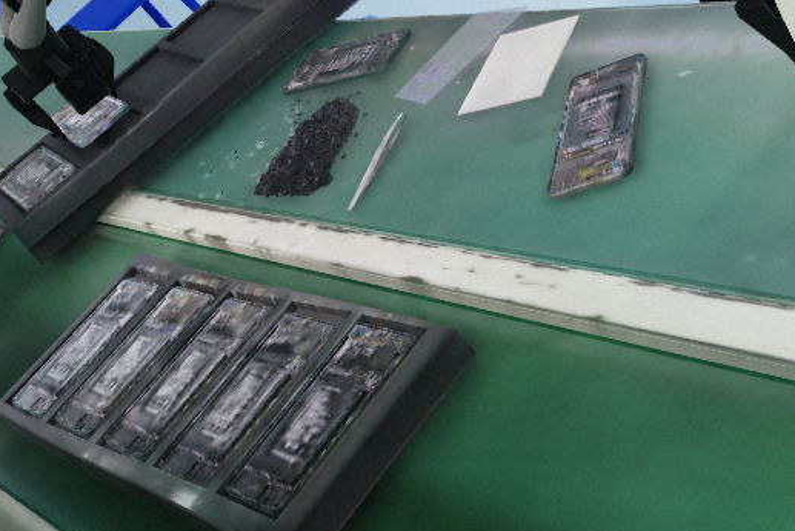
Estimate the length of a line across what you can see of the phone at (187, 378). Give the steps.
Actual size ≈ 16.6 cm
Opposite edges: (121, 452), (254, 303)
Size in the image = √((254 - 121)² + (452 - 303)²) = 200 px
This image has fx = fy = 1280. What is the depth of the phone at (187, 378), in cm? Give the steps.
Distance from the camera = focal length × actual size / size in the image = 1280 × 16.6 / 200 = 106.2 cm
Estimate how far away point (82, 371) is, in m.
1.19
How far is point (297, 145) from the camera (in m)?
1.34
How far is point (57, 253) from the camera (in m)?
1.53
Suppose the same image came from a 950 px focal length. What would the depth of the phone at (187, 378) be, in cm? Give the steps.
Distance from the camera = focal length × actual size / size in the image = 950 × 16.6 / 200 = 78.9 cm
